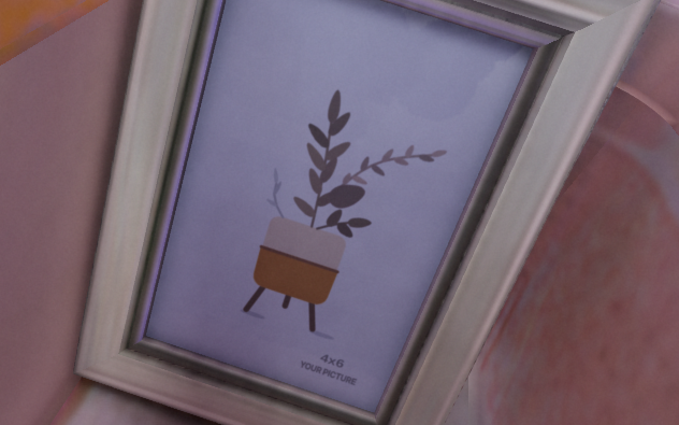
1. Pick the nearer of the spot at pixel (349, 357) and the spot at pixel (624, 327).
The spot at pixel (624, 327)
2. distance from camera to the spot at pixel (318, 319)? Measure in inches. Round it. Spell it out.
Seven inches
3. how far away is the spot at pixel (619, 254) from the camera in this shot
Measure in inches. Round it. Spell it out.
Seven inches
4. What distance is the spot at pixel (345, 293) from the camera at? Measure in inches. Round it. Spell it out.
Seven inches
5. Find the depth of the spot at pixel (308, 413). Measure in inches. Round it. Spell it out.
Seven inches
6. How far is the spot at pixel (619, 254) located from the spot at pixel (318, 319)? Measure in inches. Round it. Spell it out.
Four inches
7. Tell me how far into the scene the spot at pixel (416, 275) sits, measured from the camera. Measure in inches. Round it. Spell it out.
Seven inches
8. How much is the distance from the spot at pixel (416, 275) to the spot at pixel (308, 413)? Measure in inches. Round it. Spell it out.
Three inches
